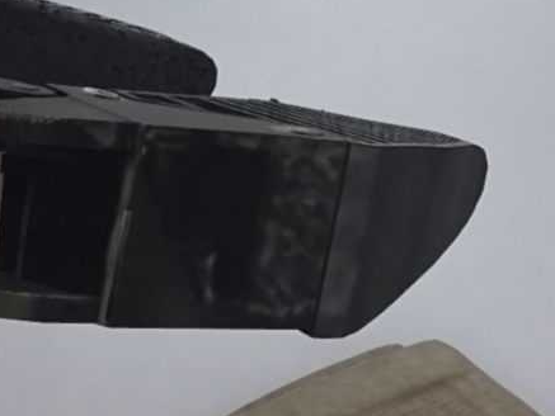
Relative to the camera, point (29, 293) sits at a depth of 444 mm.
Of point (413, 18) and point (48, 81), the one with the larger depth is point (413, 18).
In this image, the depth of point (549, 162) is roughly 984 mm.
The front-to-back separation from point (370, 362) back to point (314, 58) is 159 mm.
The distance from point (48, 81) to point (370, 362) is 317 mm.
The real-world distance between point (220, 397) and point (549, 162) is approximately 137 mm.
The picture puts point (220, 397) at a depth of 899 mm.
